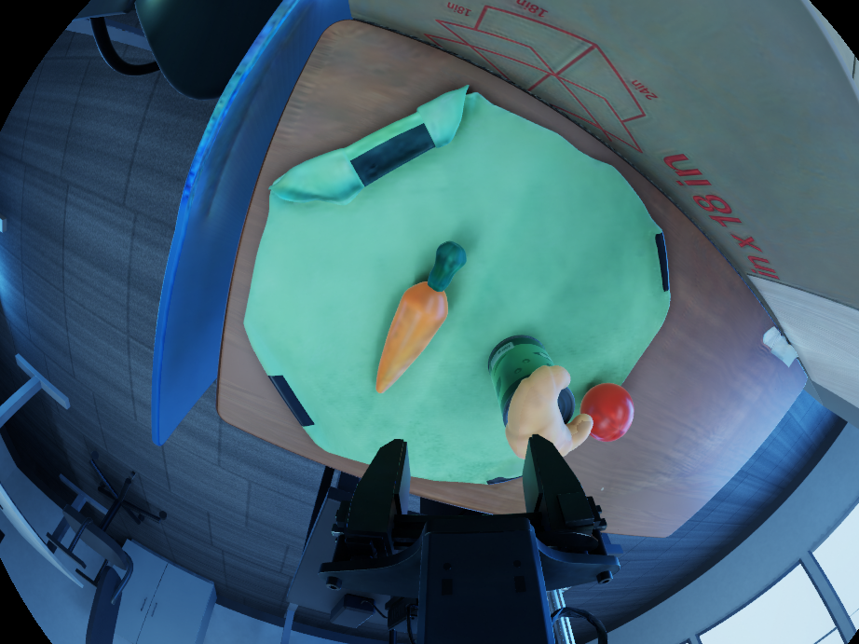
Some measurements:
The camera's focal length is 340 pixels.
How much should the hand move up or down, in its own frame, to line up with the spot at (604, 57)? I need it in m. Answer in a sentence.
For the arm to point straight at the spot at (604, 57), its up/down shift in gripper coordinates is 0.178 meters up.
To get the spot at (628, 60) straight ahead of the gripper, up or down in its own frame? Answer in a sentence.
For pointing at the spot at (628, 60), the required vertical shift in the gripper's frame is up.
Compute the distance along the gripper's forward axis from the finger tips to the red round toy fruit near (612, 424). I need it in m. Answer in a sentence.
Projected onto the approach axis, the distance from the fingertips to the red round toy fruit near (612, 424) comes to 0.068 meters.
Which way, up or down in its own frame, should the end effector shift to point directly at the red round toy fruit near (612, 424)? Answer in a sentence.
To aim directly at the red round toy fruit near (612, 424), the end effector must shift, in its own frame, down.
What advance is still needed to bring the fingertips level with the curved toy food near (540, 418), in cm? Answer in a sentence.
Looking down the gripper's axis, the fingertips are behind the curved toy food near (540, 418) by 2.3 centimeters.
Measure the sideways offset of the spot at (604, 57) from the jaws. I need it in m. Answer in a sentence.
The lateral shift required before the jaws line up with the spot at (604, 57) is 0.062 meters to the right.
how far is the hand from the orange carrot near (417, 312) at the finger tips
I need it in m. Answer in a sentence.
Measured from the fingertips, the orange carrot near (417, 312) is 0.086 meters away.
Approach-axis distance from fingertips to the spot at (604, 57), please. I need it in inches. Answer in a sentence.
Along the gripper's pointing direction, the spot at (604, 57) lies ahead of the fingertips by 1.5 inches.
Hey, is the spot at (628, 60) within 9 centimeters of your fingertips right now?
No.
